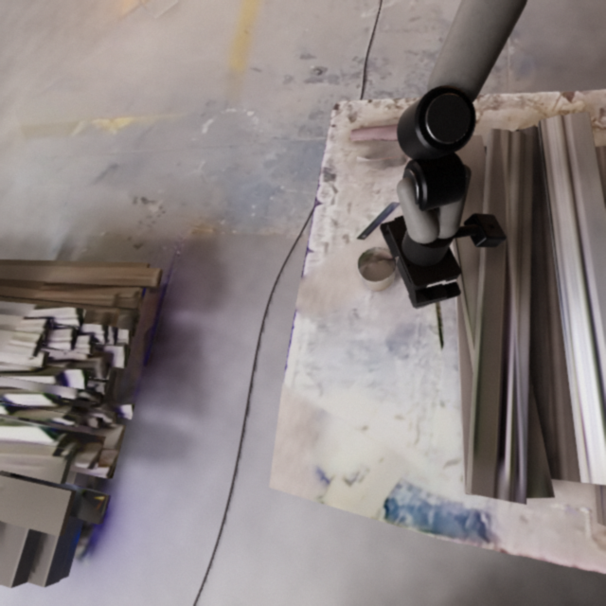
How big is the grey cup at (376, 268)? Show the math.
Physical size ≈ 7.6 cm
Edge pixels: (376, 247), (376, 291)
Size in the image = 291 - 247 = 44 px
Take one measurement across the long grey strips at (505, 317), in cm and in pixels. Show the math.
Physical size ≈ 58.6 cm
Edge pixels: (495, 498), (517, 130)
Size in the image = sqrt((517 - 495)^2 + (498 - 130)^2) = 369 px
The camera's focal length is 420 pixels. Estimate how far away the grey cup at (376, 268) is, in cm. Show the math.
Depth = focal length * physical size / size in the image = 420 * 7.6 / 44 = 72.5 cm
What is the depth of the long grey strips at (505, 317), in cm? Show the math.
Depth = focal length * physical size / size in the image = 420 * 58.6 / 369 = 66.7 cm
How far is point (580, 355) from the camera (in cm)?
59.7
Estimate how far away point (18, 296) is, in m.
1.676
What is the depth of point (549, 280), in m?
0.656
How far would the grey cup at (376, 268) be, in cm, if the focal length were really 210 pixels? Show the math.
Depth = focal length * physical size / size in the image = 210 * 7.6 / 44 = 36.3 cm
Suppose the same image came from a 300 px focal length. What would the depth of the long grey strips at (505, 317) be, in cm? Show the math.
Depth = focal length * physical size / size in the image = 300 * 58.6 / 369 = 47.6 cm
